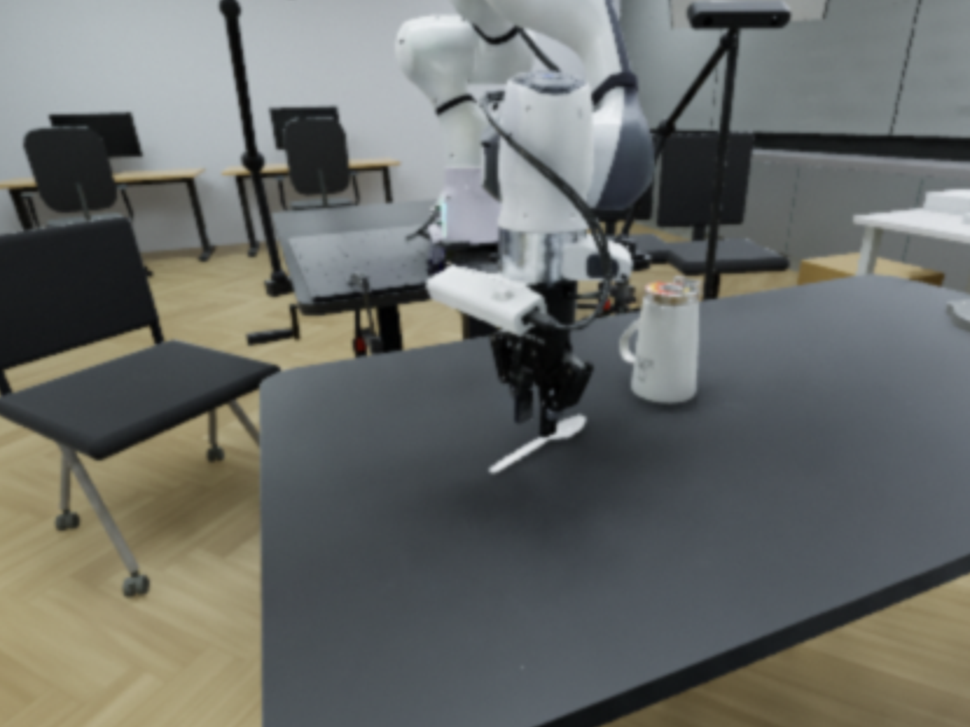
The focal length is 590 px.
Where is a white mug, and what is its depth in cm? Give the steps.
Position in the image: (667, 344)
Edge pixels: (656, 401), (661, 306)
Span in pixels = √((661 − 656)² + (401 − 306)²) = 95 px
Physical span ≈ 12.5 cm
Distance = focal length × physical span / span in pixels = 590 × 12.5 / 95 = 77.6 cm
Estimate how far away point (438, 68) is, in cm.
102.9
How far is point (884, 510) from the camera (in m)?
0.559
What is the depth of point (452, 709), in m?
0.387
